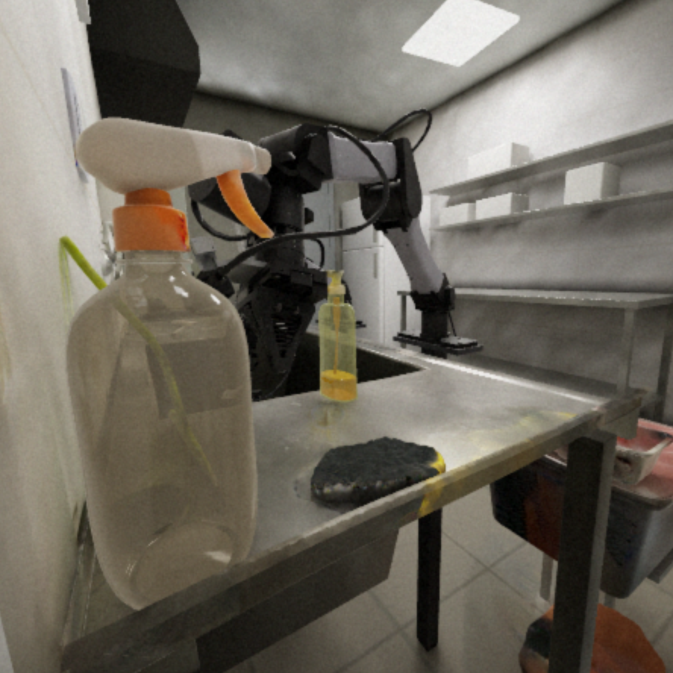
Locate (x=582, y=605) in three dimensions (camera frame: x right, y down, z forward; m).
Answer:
(0.318, 0.346, 0.450)

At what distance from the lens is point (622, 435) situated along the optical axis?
1.423 ft

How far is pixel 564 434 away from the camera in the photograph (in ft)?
1.092

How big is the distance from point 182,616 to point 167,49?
1915mm

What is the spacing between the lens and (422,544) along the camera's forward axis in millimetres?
927

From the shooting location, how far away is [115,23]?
1315mm

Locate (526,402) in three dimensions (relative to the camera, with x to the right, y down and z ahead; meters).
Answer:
(0.248, 0.086, 0.451)

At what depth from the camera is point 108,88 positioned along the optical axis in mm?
1579

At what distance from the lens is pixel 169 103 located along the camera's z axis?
1.731 meters

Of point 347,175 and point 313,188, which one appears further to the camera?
point 347,175

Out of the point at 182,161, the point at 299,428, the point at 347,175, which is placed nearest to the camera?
the point at 182,161

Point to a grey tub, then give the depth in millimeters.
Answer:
(625,566), 606 millimeters

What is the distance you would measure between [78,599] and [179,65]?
6.135 ft

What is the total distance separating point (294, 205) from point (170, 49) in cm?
159.8

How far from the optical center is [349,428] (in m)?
0.387

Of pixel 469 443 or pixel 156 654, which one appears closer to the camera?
pixel 156 654

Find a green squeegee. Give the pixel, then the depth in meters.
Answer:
[100,281], 0.255 meters

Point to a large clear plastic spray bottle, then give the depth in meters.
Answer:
(152, 325), 0.149 meters

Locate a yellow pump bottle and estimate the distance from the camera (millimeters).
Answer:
[334, 340], 459 millimeters

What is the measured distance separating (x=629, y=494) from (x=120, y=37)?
2078mm

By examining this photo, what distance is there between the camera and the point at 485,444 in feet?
1.121
